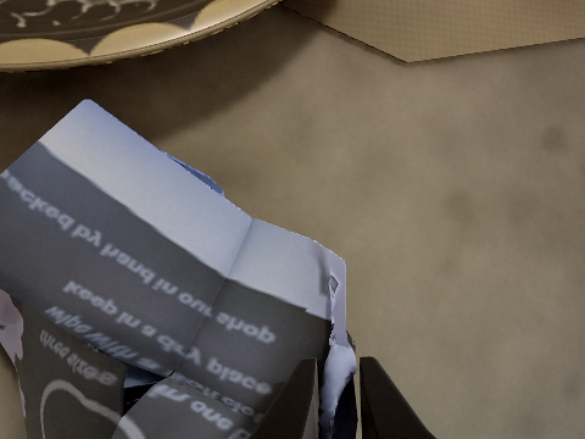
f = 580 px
What depth does the camera see point 45,417 at, in centimetres?
14.2 cm.
Please report the distance between the lens and point 450,251. Measure in centimetres.
21.6 cm.
Figure out whether point 307,100 or point 555,23 is nearer the camera.
Point 307,100.
Estimate the distance from the camera to point 93,127. Measure in centimetres.
12.3 cm.
